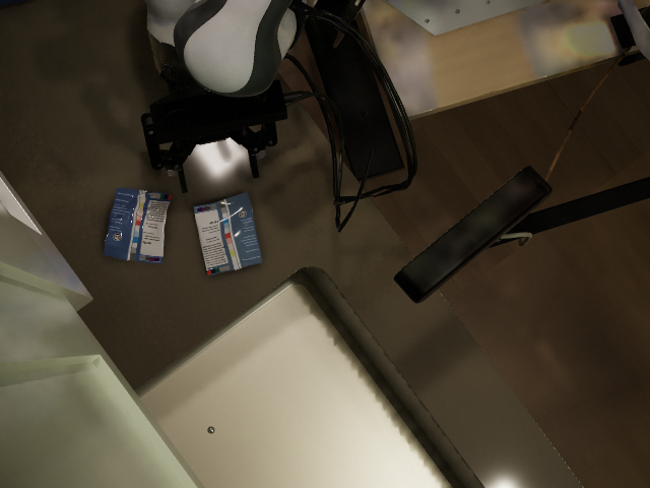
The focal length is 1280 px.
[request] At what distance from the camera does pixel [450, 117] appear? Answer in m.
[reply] 2.48 m
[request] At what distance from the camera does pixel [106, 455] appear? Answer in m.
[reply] 0.58 m
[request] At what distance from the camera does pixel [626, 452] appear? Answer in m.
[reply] 2.46 m
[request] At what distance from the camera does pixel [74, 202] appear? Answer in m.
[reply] 1.49 m
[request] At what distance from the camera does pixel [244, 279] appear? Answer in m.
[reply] 1.50 m
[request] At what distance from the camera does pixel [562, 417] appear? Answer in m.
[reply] 2.45 m
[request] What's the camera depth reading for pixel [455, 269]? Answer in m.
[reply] 1.23 m
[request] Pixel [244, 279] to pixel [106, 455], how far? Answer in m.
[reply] 0.92 m
